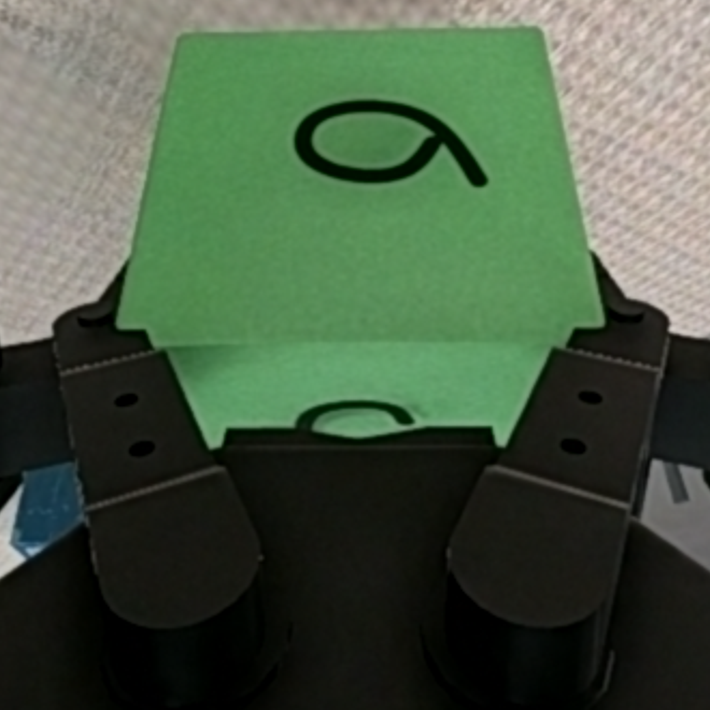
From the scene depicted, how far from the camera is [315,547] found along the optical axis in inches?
2.99

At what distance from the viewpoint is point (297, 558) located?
75 mm

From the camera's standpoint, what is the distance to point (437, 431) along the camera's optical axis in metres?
0.092

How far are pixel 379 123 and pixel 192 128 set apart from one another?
3.2cm

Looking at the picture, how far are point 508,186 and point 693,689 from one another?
0.245 feet

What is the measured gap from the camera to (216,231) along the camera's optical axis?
11.6 centimetres

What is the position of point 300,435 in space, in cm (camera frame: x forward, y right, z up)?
(9.1, -0.6, -0.8)

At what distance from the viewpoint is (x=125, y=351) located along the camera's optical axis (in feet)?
0.340

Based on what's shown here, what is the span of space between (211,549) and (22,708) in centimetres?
1.7

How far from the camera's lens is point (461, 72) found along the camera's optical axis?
13.0 centimetres

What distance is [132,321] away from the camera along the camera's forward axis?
0.359ft

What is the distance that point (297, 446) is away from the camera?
8.9 cm

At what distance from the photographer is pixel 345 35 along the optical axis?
135 mm

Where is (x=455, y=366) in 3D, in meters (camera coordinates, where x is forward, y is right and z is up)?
(0.113, 0.015, -0.001)

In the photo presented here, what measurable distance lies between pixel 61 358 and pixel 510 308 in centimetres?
6.1

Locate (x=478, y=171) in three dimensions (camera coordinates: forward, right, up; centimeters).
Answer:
(12.0, 2.0, 3.0)

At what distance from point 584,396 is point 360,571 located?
0.031 metres

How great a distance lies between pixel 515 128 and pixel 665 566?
7.6 cm
